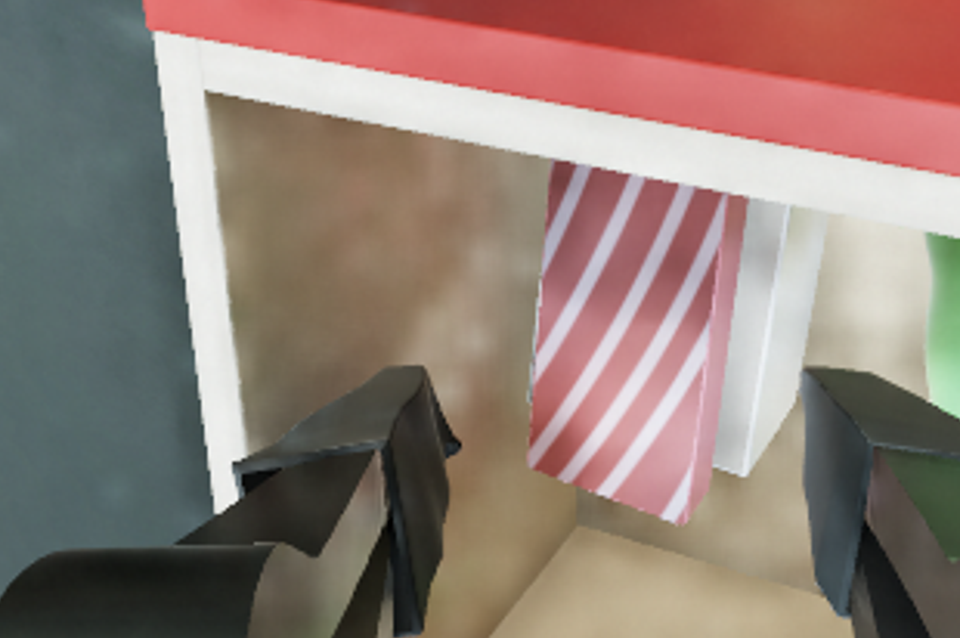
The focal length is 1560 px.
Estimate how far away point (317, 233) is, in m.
0.179
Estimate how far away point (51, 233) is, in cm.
32.0
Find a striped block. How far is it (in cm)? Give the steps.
Location: (664, 351)
Edges: (539, 330), (726, 355)
Apparent size = √((726 - 539)² + (355 - 330)²) = 189 px
Real size ≈ 2.6 cm
Distance = focal length · real size / apparent size = 1560 · 2.6 / 189 = 21.5 cm
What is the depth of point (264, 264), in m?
0.170
